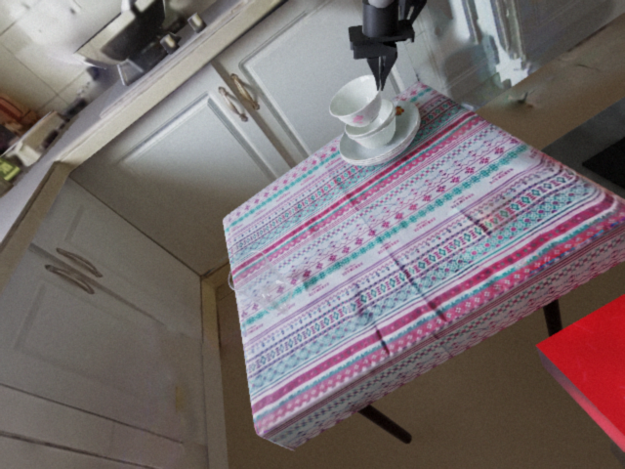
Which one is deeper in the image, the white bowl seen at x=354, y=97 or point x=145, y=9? point x=145, y=9
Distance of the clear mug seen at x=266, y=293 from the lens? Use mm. around 582 mm
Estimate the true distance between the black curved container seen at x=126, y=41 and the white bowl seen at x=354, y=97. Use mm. around 807 mm
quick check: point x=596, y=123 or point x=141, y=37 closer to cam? point x=596, y=123
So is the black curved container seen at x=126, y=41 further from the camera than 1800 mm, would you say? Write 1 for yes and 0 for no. 0
